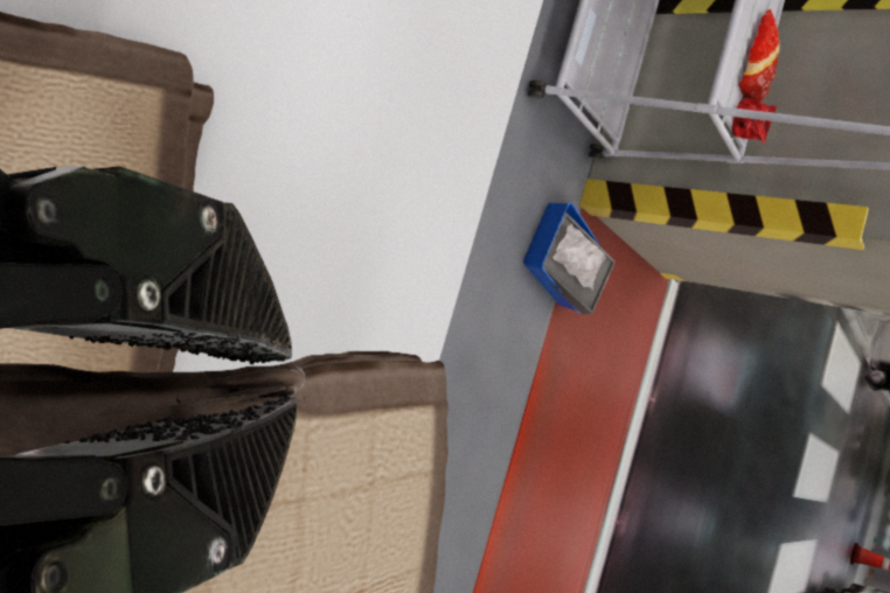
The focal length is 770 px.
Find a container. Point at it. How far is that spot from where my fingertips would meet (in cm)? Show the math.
Where the fingertips would meet: at (270, 378), depth ~ 19.8 cm
Container: at (567, 263), depth ~ 211.1 cm
Forward = object depth - fingertip depth = 211.1 - 19.8 = 191.3 cm
Right of the fingertips ~ 10.7 cm
Down from the fingertips ~ -23.4 cm
Total distance = sqrt(forward**2 + right**2 + down**2) = sqrt(191.3**2 + 10.7**2 + (-23.4)**2) = 193.0 cm
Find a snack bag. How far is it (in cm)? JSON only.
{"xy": [759, 82], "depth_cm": 189.0}
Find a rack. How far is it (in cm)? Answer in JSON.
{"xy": [582, 69], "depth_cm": 199.7}
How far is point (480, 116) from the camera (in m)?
0.538
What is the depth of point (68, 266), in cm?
10.9
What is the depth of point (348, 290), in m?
0.465
